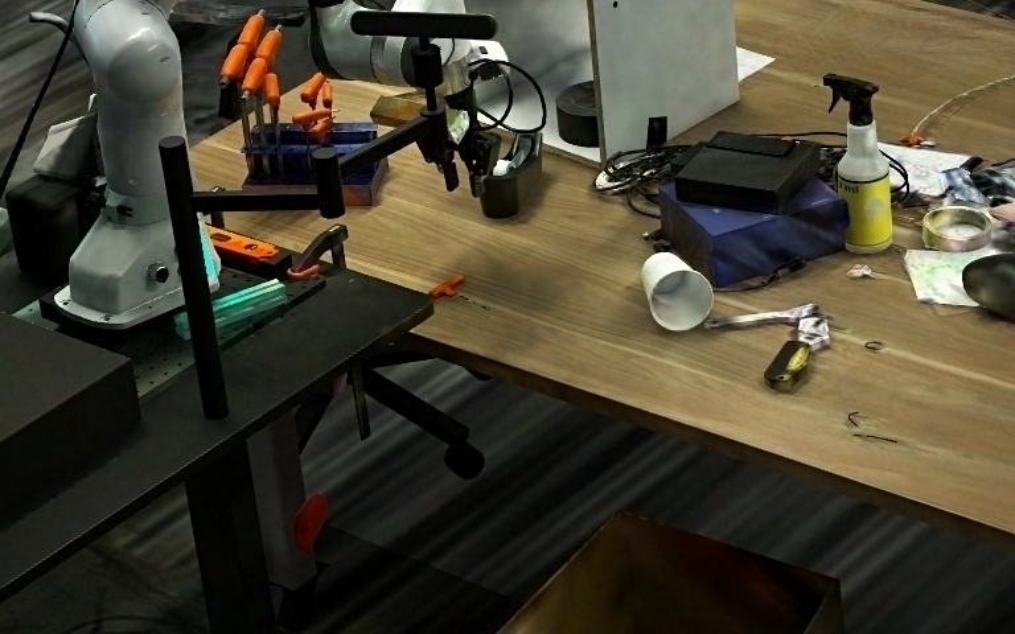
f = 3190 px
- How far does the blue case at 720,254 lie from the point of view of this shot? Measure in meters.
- 4.29 meters
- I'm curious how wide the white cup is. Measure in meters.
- 0.08 meters
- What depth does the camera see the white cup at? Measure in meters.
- 4.29 meters
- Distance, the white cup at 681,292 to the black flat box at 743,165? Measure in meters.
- 0.21 meters
